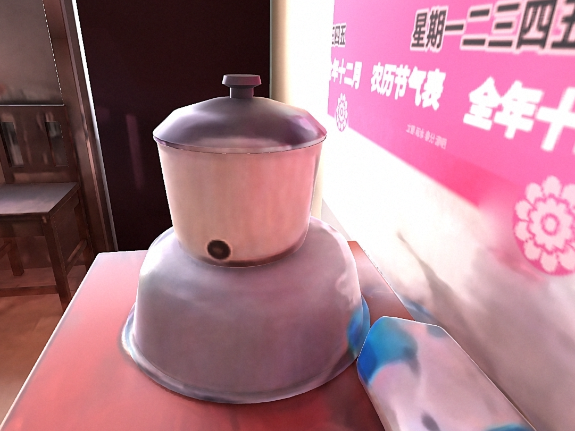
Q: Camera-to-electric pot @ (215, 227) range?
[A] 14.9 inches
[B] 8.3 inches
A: A
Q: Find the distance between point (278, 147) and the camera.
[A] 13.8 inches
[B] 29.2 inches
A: A
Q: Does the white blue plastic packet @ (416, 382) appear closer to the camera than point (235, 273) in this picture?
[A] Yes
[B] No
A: A
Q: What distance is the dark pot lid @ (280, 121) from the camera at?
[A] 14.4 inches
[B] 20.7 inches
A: A
